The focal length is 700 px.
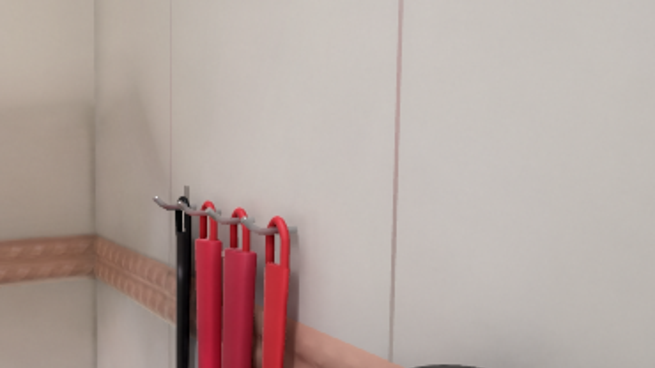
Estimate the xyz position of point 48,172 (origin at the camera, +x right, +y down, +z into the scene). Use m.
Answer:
(-0.269, -0.011, 0.683)

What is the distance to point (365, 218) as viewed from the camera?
0.318 meters

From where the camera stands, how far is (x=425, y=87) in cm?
28.2

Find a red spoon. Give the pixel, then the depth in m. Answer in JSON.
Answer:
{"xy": [273, 321], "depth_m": 0.363}

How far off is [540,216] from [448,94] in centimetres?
6.4

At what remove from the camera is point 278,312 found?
36.0cm

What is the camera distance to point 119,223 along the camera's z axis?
64.2 centimetres

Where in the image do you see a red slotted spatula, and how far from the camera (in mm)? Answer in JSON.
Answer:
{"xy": [245, 275], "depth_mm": 397}

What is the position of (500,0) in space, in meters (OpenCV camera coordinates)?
(0.061, -0.065, 0.248)

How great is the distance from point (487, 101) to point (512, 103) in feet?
0.039

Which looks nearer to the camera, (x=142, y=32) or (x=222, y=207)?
(x=222, y=207)

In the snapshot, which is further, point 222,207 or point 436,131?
point 222,207

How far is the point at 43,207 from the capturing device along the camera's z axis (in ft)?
2.238

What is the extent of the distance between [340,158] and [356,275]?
56 millimetres

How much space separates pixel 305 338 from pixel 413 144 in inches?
5.10

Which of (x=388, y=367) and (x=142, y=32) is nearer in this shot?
(x=388, y=367)

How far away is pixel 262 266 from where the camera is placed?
1.327ft

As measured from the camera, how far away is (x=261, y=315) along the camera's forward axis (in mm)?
404

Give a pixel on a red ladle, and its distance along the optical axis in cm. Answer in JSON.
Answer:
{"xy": [208, 255], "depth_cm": 43.9}

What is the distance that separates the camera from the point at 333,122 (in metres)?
0.339
